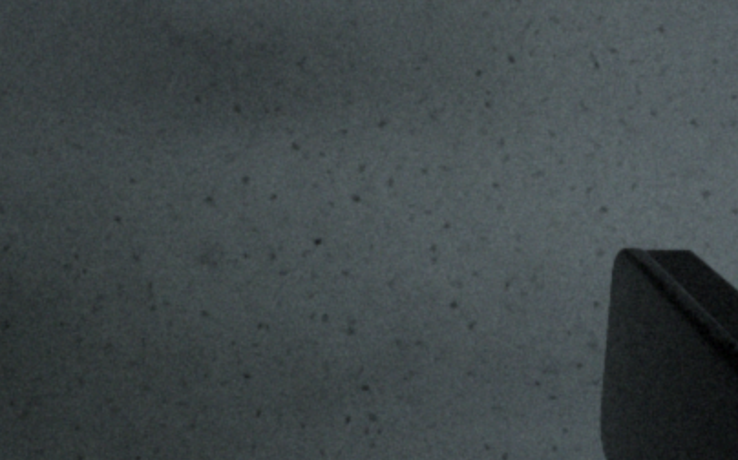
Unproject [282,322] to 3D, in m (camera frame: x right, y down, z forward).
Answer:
(-0.030, 0.032, 0.331)

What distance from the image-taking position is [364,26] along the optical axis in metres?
0.34

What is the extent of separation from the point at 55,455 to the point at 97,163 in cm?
10.0

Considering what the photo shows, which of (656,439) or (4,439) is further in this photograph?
(4,439)

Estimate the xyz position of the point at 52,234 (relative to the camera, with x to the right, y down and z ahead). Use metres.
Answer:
(-0.110, 0.002, 0.332)

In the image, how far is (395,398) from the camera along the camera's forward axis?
0.33 metres

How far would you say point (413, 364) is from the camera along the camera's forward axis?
330 millimetres

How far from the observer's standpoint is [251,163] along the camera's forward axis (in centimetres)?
33.6

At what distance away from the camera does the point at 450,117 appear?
1.111 feet

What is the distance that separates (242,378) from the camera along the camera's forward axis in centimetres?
32.9

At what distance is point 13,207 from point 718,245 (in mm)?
244

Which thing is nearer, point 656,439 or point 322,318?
point 656,439

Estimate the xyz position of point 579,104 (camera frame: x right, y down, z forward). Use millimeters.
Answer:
(74, -44, 340)

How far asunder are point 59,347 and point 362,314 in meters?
0.10

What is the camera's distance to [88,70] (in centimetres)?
33.8

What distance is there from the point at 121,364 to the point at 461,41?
0.534ft

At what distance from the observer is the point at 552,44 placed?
1.121ft

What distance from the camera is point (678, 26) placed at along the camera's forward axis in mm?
343

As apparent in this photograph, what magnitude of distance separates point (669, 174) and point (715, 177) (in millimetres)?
16

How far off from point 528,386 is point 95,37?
7.62 inches
